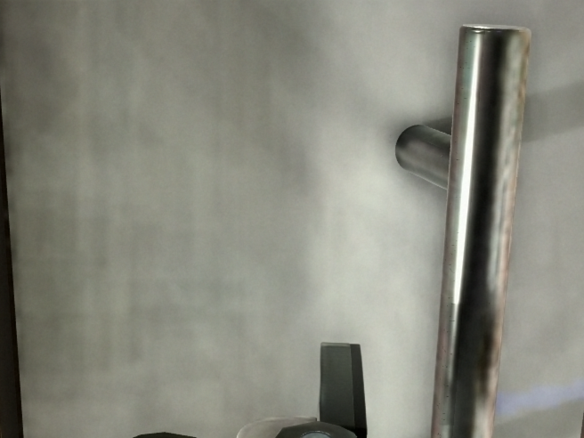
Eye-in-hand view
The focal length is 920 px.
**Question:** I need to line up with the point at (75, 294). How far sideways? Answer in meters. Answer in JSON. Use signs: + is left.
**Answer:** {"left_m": 0.073}

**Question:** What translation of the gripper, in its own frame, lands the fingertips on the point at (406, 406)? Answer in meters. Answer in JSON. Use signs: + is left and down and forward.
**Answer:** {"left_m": 0.008, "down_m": 0.018, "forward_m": 0.035}

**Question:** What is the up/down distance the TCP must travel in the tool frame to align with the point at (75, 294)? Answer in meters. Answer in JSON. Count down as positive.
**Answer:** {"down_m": -0.017}

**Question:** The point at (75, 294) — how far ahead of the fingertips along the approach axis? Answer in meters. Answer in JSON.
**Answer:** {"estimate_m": 0.010}

